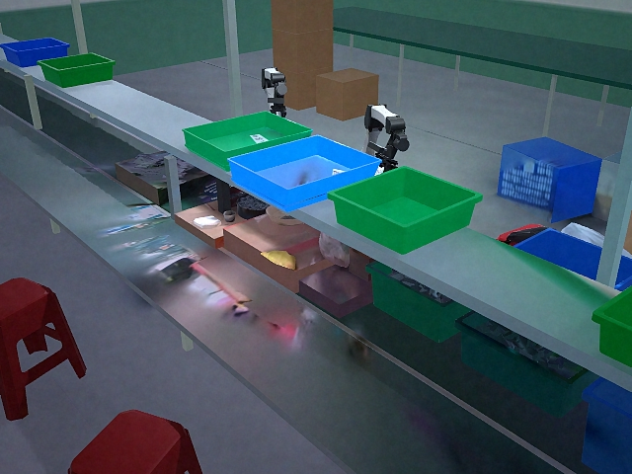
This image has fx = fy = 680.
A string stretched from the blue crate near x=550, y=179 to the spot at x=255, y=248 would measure 2.71 metres.
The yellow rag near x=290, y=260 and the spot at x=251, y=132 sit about 0.80 metres from each other.
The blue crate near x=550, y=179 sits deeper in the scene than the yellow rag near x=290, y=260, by 2.06 metres.
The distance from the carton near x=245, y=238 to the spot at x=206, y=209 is 0.43 metres.
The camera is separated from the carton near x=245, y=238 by 2.76 metres.
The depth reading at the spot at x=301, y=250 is 2.66 metres.
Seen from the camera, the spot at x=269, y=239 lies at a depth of 2.75 metres.
